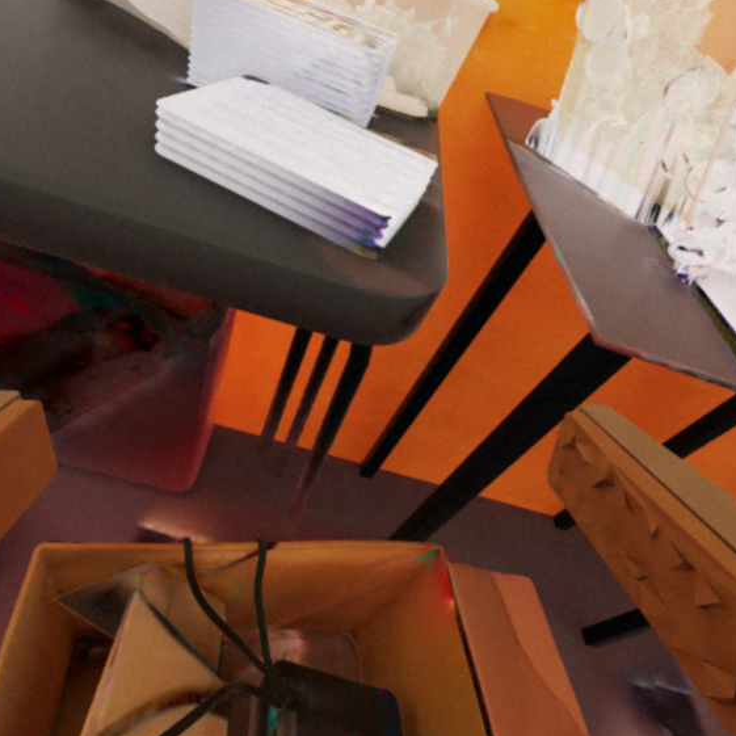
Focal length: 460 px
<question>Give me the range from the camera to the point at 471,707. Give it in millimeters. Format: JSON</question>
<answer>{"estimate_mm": 265}</answer>
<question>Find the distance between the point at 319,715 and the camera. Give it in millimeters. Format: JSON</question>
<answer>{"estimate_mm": 273}</answer>
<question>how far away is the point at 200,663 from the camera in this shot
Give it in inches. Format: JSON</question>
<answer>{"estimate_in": 10.2}</answer>
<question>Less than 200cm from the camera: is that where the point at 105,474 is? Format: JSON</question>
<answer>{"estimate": true}</answer>
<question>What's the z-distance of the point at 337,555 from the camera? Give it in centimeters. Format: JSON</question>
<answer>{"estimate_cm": 29.7}</answer>
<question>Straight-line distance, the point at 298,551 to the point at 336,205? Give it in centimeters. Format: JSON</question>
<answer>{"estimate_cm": 20.5}</answer>
